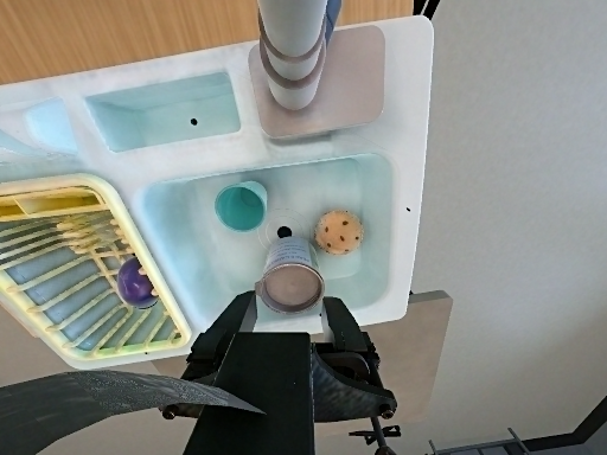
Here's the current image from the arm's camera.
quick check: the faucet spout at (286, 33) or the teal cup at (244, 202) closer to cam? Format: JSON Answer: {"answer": "faucet spout"}
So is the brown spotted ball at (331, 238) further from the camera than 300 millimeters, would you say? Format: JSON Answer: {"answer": false}
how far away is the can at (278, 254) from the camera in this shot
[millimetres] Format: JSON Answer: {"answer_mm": 190}
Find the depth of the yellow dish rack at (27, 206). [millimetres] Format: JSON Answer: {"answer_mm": 135}
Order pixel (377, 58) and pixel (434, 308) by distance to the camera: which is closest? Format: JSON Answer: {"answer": "pixel (377, 58)"}
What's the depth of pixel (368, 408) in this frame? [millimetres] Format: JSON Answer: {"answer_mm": 78}
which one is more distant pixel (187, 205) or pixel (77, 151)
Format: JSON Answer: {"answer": "pixel (187, 205)"}
